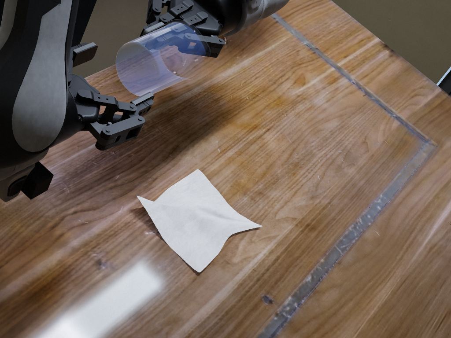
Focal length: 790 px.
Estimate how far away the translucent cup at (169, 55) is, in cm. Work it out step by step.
Actual size ≈ 11.8 cm
Edge pixels: (120, 80), (204, 38)
Size in pixels = √((204 - 120)² + (80 - 38)²) = 94 px
Depth = focal length · actual size / size in pixels = 790 · 11.8 / 94 = 99.2 cm
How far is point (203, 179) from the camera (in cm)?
118.0
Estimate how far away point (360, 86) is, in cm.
157.3
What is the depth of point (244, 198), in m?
1.201
